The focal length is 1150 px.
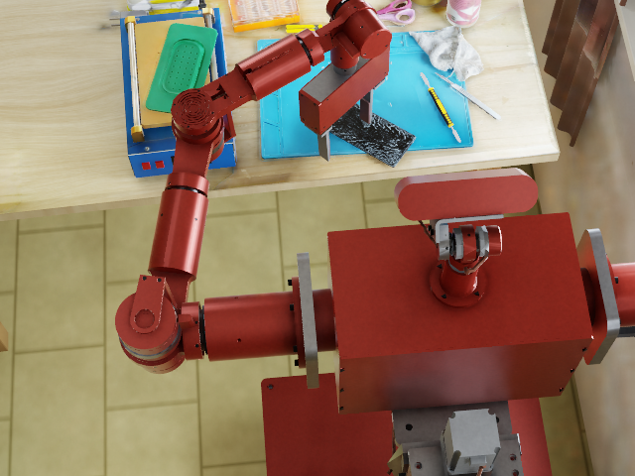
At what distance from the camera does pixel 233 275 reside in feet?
9.045

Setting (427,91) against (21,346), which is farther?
(21,346)

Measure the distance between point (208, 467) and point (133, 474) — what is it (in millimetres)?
168

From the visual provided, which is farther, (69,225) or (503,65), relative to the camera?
(69,225)

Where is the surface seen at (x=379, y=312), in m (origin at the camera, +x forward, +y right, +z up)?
(1.378, 0.074, -0.090)

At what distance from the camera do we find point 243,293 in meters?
2.737

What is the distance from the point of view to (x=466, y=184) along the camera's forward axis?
4.114ft

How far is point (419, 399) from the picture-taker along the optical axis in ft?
4.998

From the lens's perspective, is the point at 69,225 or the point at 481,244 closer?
the point at 481,244

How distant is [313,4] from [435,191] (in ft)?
2.980

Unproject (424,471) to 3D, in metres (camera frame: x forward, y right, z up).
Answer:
(1.445, 0.134, -0.294)

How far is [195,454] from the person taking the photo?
2.569m

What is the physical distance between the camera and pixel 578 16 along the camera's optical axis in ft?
7.178

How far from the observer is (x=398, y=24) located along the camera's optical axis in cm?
204.5

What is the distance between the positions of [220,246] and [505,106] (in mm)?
1019

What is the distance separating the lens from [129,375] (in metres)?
2.652

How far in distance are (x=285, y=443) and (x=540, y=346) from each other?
1036mm
